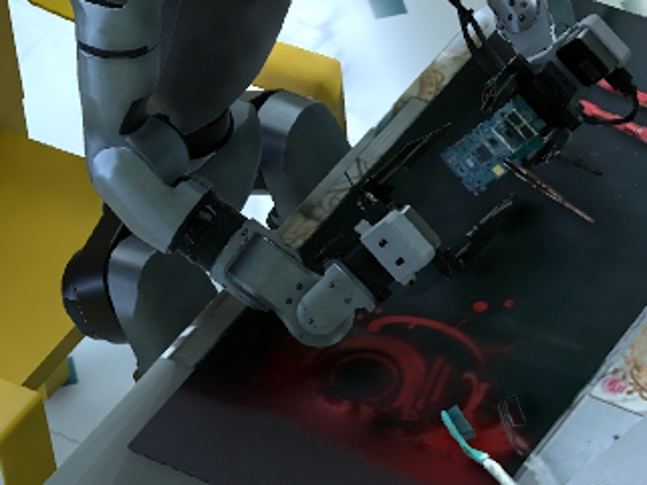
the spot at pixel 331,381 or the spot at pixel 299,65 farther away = spot at pixel 299,65
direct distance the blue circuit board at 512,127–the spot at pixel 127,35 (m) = 0.32
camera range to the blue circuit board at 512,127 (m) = 2.51
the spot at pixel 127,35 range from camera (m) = 2.45
